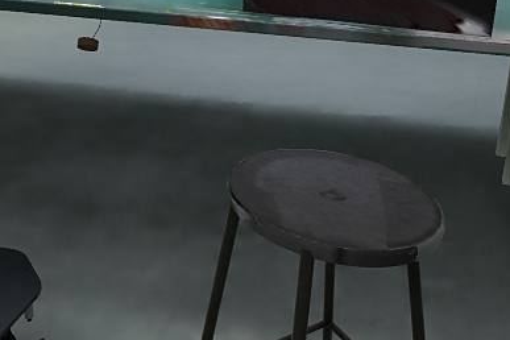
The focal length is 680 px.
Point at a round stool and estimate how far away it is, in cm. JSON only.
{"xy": [341, 203], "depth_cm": 107.9}
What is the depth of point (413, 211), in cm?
107.4
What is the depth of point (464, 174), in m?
2.622
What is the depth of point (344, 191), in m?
1.118
